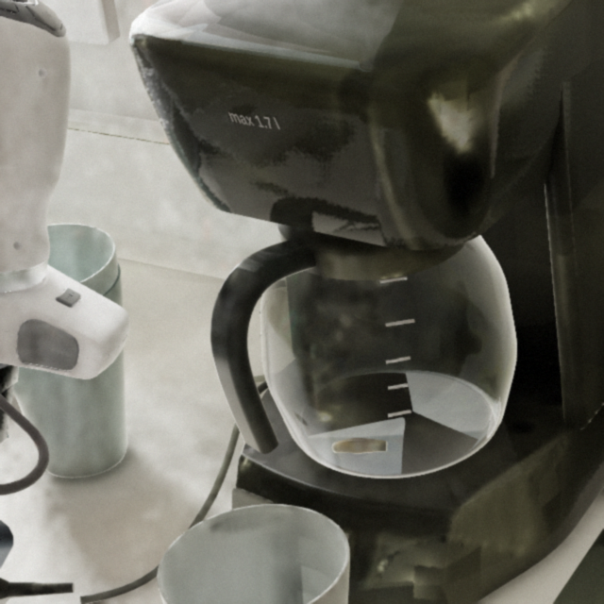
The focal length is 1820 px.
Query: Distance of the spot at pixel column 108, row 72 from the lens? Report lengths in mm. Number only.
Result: 1359
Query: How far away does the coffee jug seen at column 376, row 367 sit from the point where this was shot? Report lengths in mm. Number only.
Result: 954
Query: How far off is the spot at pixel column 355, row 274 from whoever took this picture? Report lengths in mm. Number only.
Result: 946
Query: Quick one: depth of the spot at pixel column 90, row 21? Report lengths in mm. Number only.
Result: 1320
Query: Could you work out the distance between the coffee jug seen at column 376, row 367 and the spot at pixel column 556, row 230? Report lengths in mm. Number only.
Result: 122
